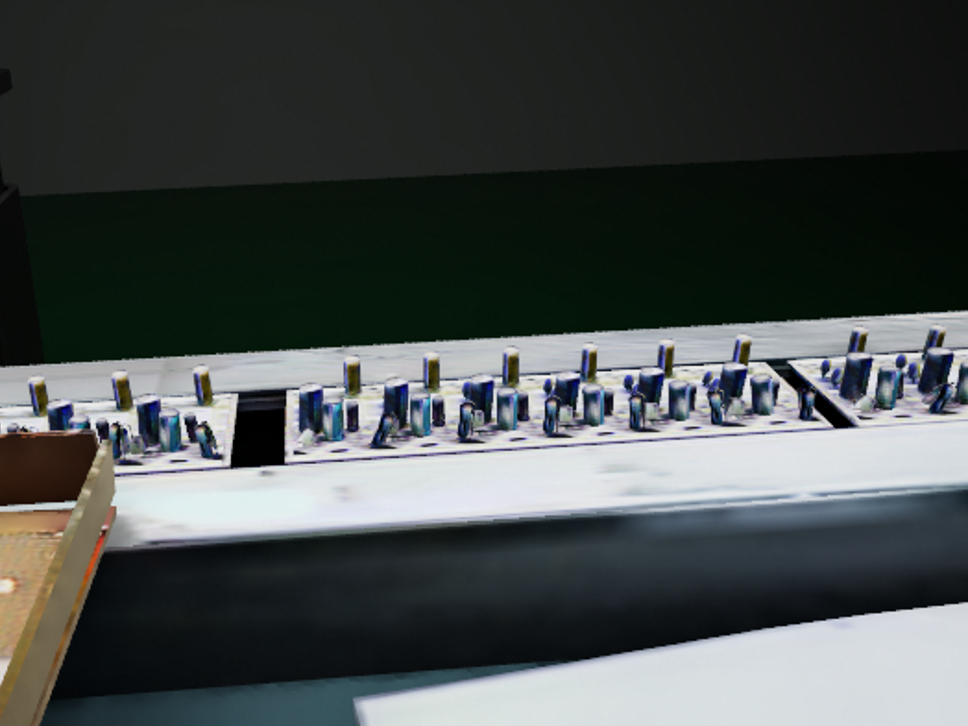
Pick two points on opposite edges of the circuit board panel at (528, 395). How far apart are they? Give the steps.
Real size ≈ 19.9 cm
Opposite edges: (286, 412), (783, 379)
Size in pixels = √((783 - 286)² + (412 - 379)²) = 498 px
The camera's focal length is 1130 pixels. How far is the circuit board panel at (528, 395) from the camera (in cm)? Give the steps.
Depth = focal length · real size / size in pixels = 1130 · 19.9 / 498 = 45.2 cm
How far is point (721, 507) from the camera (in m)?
0.388
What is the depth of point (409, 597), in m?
0.391
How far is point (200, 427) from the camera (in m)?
0.435
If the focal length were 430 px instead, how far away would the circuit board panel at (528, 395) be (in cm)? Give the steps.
Depth = focal length · real size / size in pixels = 430 · 19.9 / 498 = 17.2 cm
